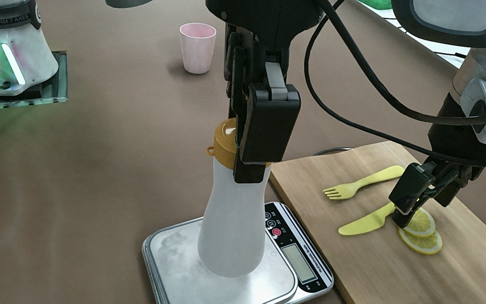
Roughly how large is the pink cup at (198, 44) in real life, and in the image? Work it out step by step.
Physical size ≈ 10.7 cm
Endpoints: (198, 23), (198, 73)
Apparent size = 73 - 23 = 50 px
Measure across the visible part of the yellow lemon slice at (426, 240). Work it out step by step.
Physical size ≈ 5.5 cm
Endpoints: (401, 239), (442, 242)
Apparent size = √((442 - 401)² + (242 - 239)²) = 41 px
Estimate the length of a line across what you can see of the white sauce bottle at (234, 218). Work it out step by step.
Physical size ≈ 5.9 cm
Endpoints: (203, 214), (265, 222)
Apparent size = √((265 - 203)² + (222 - 214)²) = 63 px
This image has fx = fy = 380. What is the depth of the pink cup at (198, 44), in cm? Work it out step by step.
Depth = focal length · physical size / apparent size = 380 · 10.7 / 50 = 81.3 cm
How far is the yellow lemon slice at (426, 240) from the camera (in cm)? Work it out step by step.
Depth = focal length · physical size / apparent size = 380 · 5.5 / 41 = 51.0 cm
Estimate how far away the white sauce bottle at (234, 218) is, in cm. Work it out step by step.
Depth = focal length · physical size / apparent size = 380 · 5.9 / 63 = 35.6 cm
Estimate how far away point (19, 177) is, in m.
0.542
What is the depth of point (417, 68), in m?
0.960
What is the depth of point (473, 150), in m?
0.402
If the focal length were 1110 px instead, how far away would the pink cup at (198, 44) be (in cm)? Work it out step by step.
Depth = focal length · physical size / apparent size = 1110 · 10.7 / 50 = 237.5 cm
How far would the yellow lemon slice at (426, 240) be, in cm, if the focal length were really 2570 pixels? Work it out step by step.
Depth = focal length · physical size / apparent size = 2570 · 5.5 / 41 = 344.8 cm
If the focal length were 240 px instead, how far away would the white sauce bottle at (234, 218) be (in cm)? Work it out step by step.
Depth = focal length · physical size / apparent size = 240 · 5.9 / 63 = 22.5 cm
